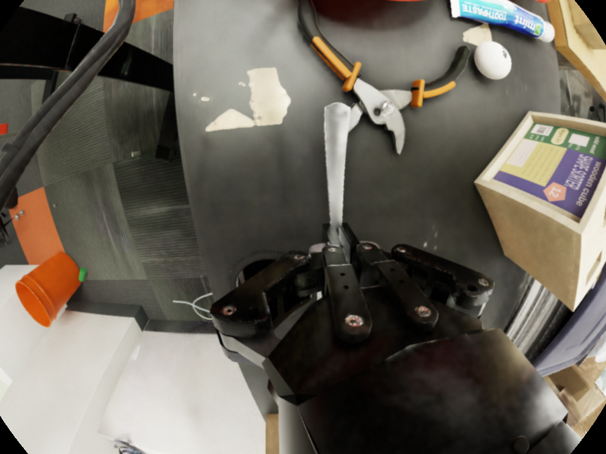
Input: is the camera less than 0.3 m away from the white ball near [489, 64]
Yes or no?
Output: yes
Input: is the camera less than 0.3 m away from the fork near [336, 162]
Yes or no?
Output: yes
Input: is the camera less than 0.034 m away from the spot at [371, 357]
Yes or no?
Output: no
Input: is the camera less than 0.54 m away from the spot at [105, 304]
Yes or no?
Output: no
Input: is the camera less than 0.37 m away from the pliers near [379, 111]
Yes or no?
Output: yes
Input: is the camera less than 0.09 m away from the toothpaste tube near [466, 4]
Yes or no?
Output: no
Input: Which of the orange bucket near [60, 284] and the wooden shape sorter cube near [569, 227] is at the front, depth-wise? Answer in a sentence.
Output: That's the wooden shape sorter cube.
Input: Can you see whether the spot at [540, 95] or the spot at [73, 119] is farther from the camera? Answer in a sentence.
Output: The more distant is the spot at [73, 119].
